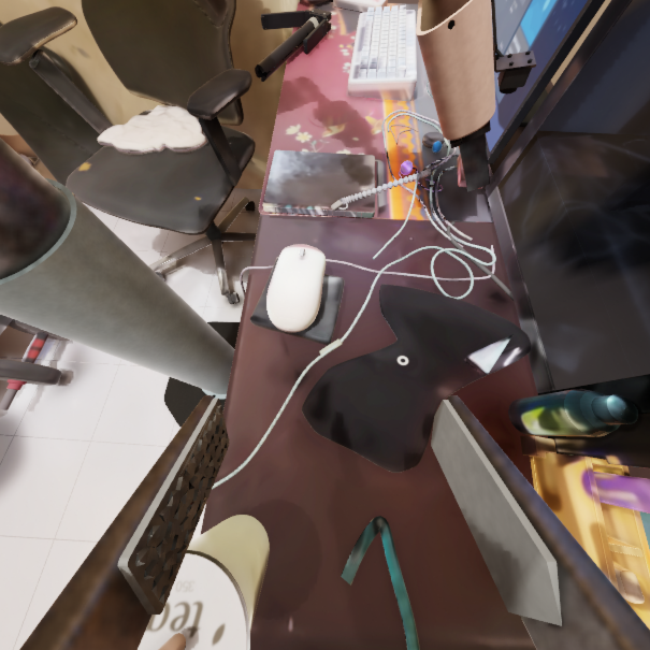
the turquoise strap seen at (x=394, y=574) depth (from camera) = 0.224 m
the white cloth seen at (x=157, y=126) depth estimate = 0.893 m
camera-to-black mini tripod seen at (x=321, y=26) distance = 0.614 m
the black office chair seen at (x=147, y=34) to the white cloth seen at (x=157, y=126) straight line = 0.220 m
